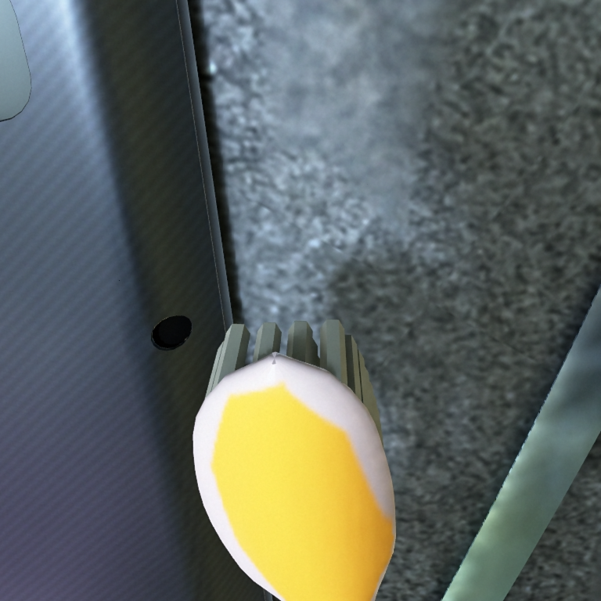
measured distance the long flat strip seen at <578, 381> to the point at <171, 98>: 3.4 inches
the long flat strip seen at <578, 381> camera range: 5.1 inches
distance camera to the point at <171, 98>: 3.8 inches
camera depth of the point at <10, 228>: 3.9 inches
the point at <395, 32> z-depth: 4.1 inches
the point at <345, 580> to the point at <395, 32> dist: 3.0 inches
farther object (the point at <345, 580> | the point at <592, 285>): The point at <592, 285>
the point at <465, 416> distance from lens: 5.3 inches
